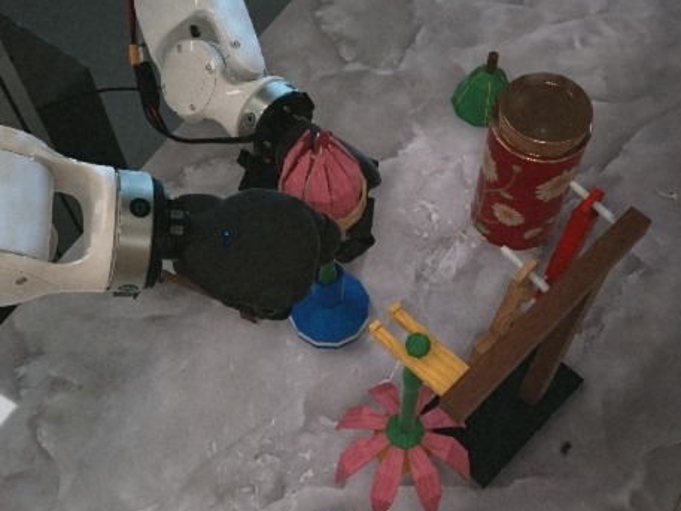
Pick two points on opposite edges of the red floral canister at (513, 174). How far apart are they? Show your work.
True size ≈ 9.7 cm
Edges: (480, 165), (569, 191)
Size in the image = √((569 − 480)² + (191 − 165)²) = 93 px
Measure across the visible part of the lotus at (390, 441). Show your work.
True size ≈ 11.1 cm
Edges: (353, 406), (442, 492)
Size in the image = √((442 − 353)² + (492 − 406)²) = 124 px
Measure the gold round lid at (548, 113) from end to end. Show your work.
True size ≈ 9.1 cm
Edges: (499, 113), (592, 113)
Size in the image = 592 − 499 = 93 px
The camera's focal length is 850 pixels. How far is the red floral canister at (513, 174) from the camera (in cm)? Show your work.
Depth = focal length × true size / size in the image = 850 × 9.7 / 93 = 88.7 cm
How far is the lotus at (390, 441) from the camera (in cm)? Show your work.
Depth = focal length × true size / size in the image = 850 × 11.1 / 124 = 76.1 cm
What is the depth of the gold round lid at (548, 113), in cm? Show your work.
Depth = focal length × true size / size in the image = 850 × 9.1 / 93 = 83.2 cm
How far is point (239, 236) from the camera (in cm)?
58.3
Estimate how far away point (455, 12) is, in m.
1.16
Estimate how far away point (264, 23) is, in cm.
214.9
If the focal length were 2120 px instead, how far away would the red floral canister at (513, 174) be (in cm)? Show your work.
Depth = focal length × true size / size in the image = 2120 × 9.7 / 93 = 221.1 cm
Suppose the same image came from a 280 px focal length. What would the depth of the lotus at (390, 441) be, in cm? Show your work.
Depth = focal length × true size / size in the image = 280 × 11.1 / 124 = 25.1 cm
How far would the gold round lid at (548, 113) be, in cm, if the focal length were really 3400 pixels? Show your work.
Depth = focal length × true size / size in the image = 3400 × 9.1 / 93 = 332.7 cm
